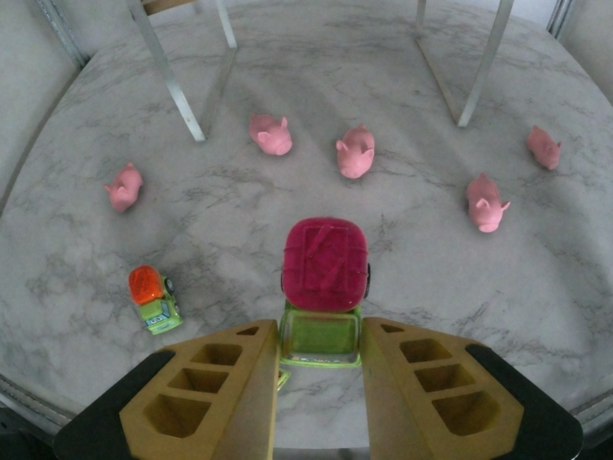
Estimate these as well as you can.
Can you estimate how far the pink toy near (543, 156) is from pixel (75, 248) (inches)? Round it. -> I'd say 21 inches.
What's the range from the camera to pixel (361, 118) (inches)? Round it. -> 11 inches, roughly.
Straight-line distance, pixel (9, 313) to pixel (158, 245) (inches)? Round it. -> Looks like 11 inches.
How far does the pink toy near (543, 156) lie from the point of view of this shot (inches)? Round it. -> I'd estimate 9 inches.
In three-dimensional space, how far apart are pixel (75, 229) and pixel (448, 201) (inches)? Round it. -> I'd say 16 inches.
what depth is pixel (75, 248) at
Report lengths in inches. Round it. -> That's 10 inches.
